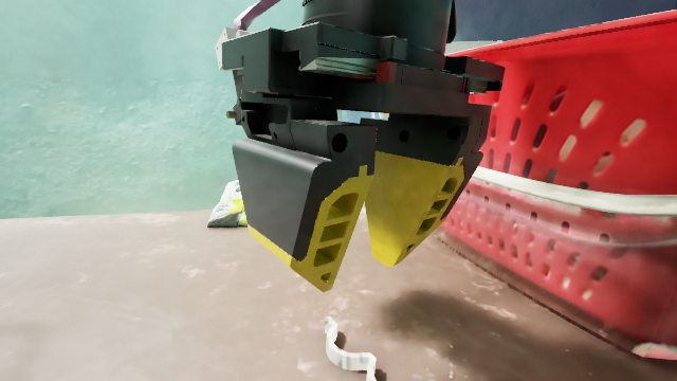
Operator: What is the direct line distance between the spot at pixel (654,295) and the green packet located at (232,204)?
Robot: approx 35.1 cm
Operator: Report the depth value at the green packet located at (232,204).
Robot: The depth is 36.7 cm.
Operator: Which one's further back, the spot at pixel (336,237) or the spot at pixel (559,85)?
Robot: The farther one is the spot at pixel (559,85).
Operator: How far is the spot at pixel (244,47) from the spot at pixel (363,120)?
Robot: It's about 8.0 cm.
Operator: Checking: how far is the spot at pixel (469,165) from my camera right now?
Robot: It's 14.4 cm away.
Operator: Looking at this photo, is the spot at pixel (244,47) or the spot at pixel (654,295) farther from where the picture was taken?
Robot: The more distant is the spot at pixel (654,295).
